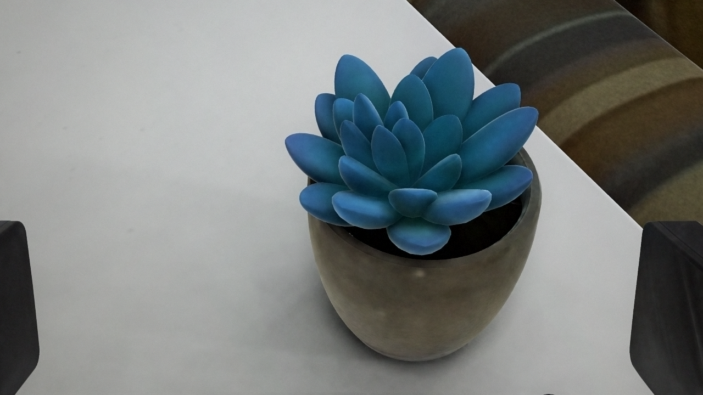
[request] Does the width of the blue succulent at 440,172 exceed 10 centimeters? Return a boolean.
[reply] False
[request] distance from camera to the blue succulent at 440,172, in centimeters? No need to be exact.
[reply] About 19 centimeters.
